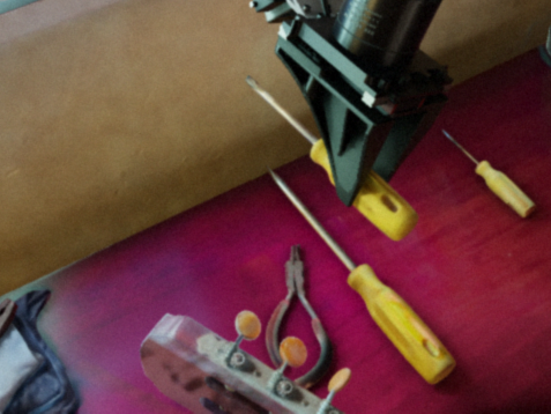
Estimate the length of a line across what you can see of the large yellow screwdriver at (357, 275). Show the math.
Real size ~ 25.3 cm
Edges: (270, 175), (445, 375)
Size in pixels = sqrt((445 - 270)**2 + (375 - 175)**2) = 266 px
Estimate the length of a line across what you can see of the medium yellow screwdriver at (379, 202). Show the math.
Real size ~ 4.4 cm
Edges: (362, 187), (411, 232)
Size in pixels = sqrt((411 - 362)**2 + (232 - 187)**2) = 67 px
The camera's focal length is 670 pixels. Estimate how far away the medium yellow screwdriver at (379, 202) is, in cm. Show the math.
Distance from the camera = focal length * real size / size in pixels = 670 * 4.4 / 67 = 44.0 cm
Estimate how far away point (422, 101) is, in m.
0.43
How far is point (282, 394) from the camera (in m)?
0.43
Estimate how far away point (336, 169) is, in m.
0.47
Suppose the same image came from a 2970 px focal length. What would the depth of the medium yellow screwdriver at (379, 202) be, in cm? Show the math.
Distance from the camera = focal length * real size / size in pixels = 2970 * 4.4 / 67 = 195.0 cm
